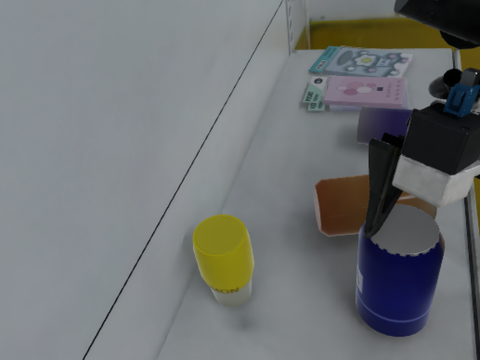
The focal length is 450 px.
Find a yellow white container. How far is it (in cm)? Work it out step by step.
Position in the image: (233, 281)
Endpoints: (198, 268), (252, 253)
Span in the image = sqrt((252 - 198)^2 + (268 - 253)^2) = 56 px
Actual span: about 5.4 cm
Depth = focal length * actual span / span in the image = 450 * 5.4 / 56 = 43.4 cm
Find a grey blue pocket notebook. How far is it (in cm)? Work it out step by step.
Position in the image: (384, 63)
Endpoints: (317, 59), (409, 64)
Span in the image = sqrt((409 - 317)^2 + (64 - 59)^2) = 92 px
Actual span: about 15.4 cm
Depth = focal length * actual span / span in the image = 450 * 15.4 / 92 = 75.3 cm
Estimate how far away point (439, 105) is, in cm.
24.5
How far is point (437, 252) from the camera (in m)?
0.346
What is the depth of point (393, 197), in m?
0.358
